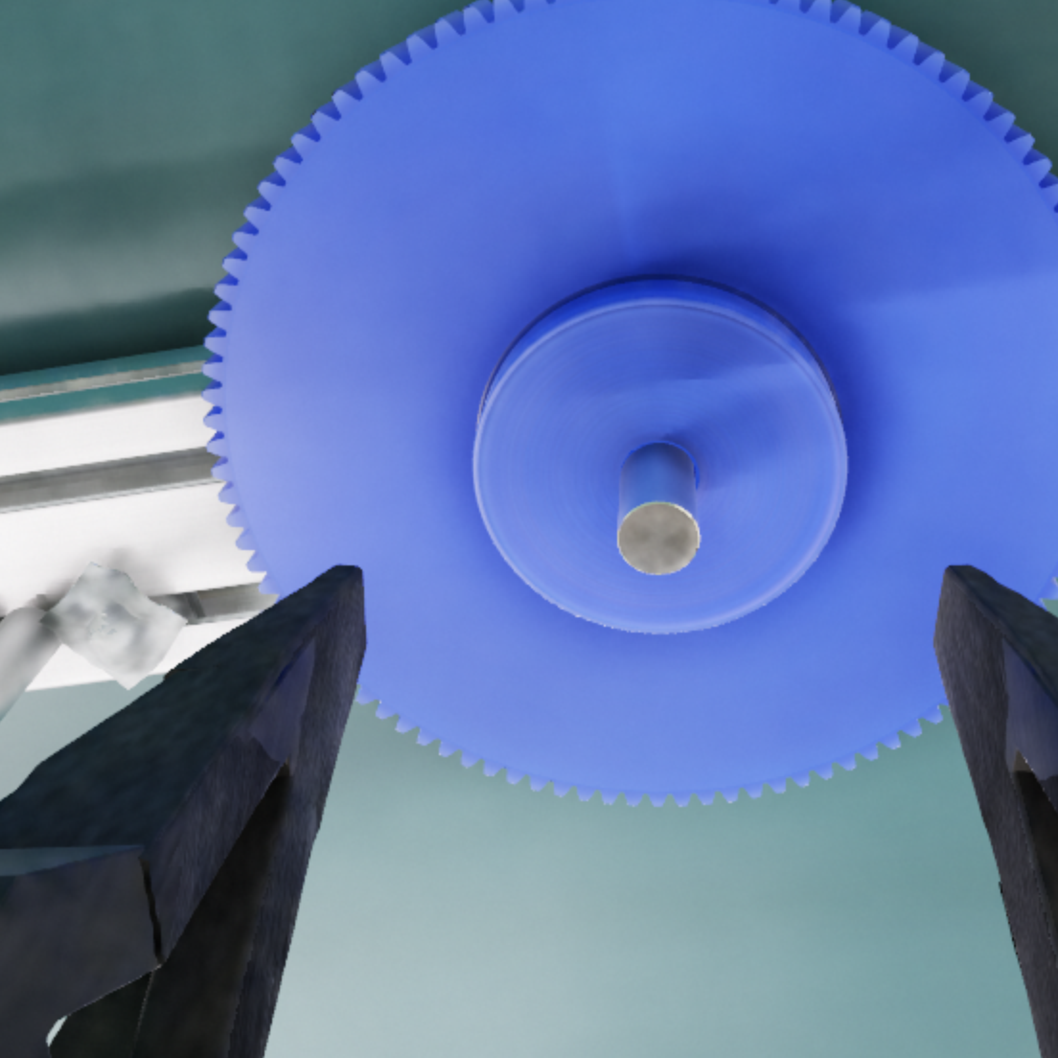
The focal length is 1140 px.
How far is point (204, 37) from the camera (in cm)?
21.7
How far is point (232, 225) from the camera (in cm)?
23.1
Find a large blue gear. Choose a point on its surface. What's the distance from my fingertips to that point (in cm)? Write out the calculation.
Where the fingertips would meet: at (651, 617), depth ~ 15.0 cm
Large blue gear: at (924, 391), depth ~ 18.7 cm
Ahead = object depth - fingertip depth = 18.7 - 15.0 = 3.7 cm
Right of the fingertips ~ 4.5 cm
Down from the fingertips ~ -2.9 cm
Distance = sqrt(ahead**2 + right**2 + down**2) = sqrt(3.7**2 + 4.5**2 + (-2.9)**2) = 6.5 cm
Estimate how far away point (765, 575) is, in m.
0.19
